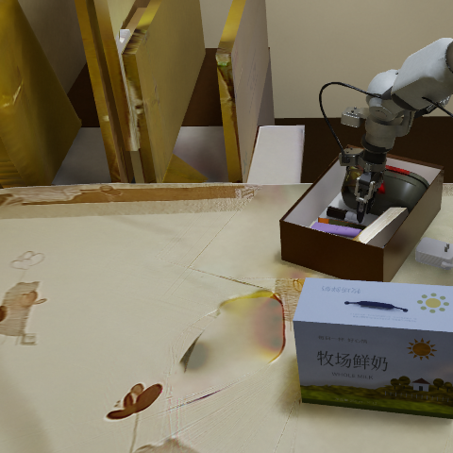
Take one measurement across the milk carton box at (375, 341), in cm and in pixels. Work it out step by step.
True size ~ 23.1 cm
Edge pixels: (371, 410), (379, 282)
Size in the image = sqrt((379 - 371)**2 + (410 - 282)**2) = 128 px
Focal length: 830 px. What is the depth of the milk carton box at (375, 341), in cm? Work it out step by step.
Distance from the camera = focal length * true size / size in the image = 830 * 23.1 / 128 = 149.8 cm
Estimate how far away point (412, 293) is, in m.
1.44
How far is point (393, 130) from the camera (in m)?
1.72
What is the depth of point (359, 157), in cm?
179.7
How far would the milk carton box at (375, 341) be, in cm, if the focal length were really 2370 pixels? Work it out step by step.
Distance from the camera = focal length * true size / size in the image = 2370 * 23.1 / 128 = 427.7 cm
